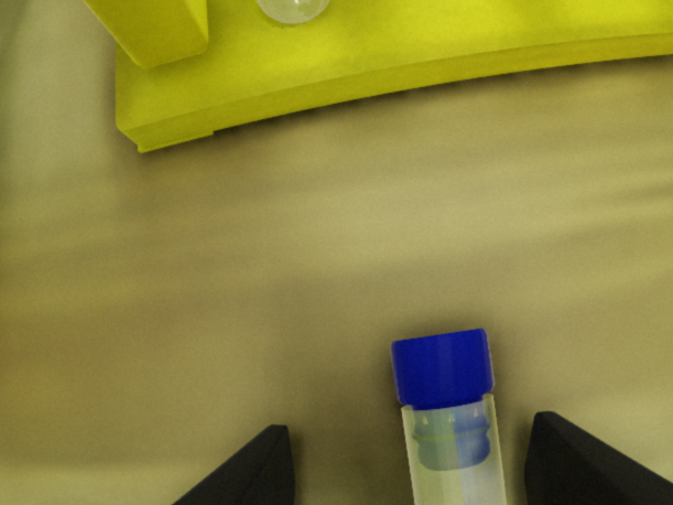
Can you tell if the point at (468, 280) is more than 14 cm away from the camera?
No
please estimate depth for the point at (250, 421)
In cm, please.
9.7
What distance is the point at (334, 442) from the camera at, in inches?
3.7
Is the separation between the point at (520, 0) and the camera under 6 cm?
No
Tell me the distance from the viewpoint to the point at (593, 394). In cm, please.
9.1
